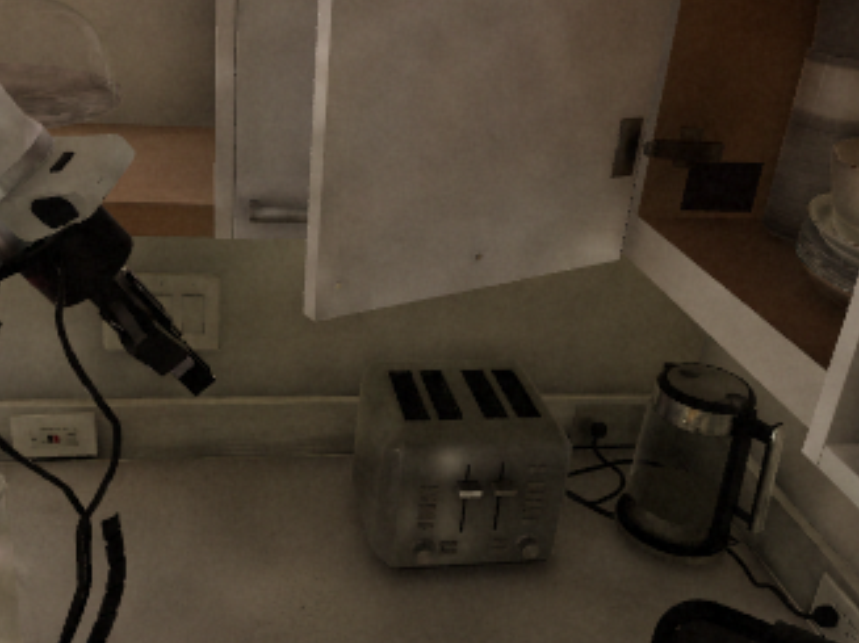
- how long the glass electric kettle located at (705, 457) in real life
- 10.3 inches
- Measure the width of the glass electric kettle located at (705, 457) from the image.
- 7.2 inches
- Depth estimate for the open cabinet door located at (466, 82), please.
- 31.5 inches
